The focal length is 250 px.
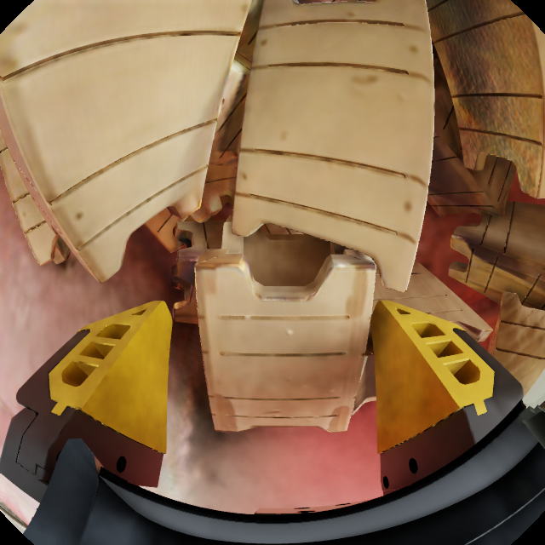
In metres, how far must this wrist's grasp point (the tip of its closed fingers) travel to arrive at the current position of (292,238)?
0.041

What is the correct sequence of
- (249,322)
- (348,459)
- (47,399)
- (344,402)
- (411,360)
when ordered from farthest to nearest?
(348,459) → (344,402) → (249,322) → (411,360) → (47,399)

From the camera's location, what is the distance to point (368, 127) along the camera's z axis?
6.5 cm

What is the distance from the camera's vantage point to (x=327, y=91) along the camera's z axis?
0.066m

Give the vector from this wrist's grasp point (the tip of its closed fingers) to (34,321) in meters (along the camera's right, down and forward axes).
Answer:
(-0.156, 0.017, 0.008)

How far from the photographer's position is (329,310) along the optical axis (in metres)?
0.086

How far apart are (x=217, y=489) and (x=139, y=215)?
0.503ft

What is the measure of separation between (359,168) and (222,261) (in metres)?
0.055

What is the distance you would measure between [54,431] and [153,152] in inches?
3.08

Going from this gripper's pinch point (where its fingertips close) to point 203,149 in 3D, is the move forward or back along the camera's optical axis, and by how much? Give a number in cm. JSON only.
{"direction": "back", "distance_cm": 1.9}

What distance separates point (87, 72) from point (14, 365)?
0.163 m

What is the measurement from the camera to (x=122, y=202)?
0.210 feet

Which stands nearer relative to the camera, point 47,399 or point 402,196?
point 47,399

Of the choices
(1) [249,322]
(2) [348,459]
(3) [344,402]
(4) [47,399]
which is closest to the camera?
(4) [47,399]

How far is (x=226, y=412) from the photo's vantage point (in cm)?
12.0

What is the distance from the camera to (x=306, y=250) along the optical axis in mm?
128

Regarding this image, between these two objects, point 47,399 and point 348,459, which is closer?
point 47,399

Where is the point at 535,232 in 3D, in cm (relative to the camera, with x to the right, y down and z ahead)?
(16.3, -2.5, 9.1)

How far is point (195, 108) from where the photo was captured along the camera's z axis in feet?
0.212

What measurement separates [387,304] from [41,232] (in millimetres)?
169

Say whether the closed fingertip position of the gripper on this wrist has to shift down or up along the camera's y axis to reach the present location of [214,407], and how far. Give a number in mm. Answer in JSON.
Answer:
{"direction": "down", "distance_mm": 58}

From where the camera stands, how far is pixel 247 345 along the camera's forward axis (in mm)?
95

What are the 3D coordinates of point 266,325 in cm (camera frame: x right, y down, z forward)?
(-0.2, 1.9, 9.0)

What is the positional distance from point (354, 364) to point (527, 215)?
15.6 cm

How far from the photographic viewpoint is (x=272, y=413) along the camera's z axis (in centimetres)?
11.8

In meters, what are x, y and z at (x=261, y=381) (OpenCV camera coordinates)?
(-0.005, 0.049, 0.105)
